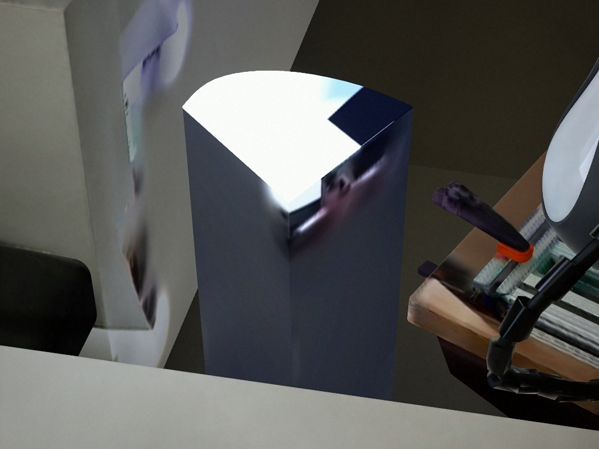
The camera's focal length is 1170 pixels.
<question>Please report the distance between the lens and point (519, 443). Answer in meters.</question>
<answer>0.92</answer>
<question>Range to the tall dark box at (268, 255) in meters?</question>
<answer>1.35</answer>
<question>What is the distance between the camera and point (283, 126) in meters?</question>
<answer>1.36</answer>
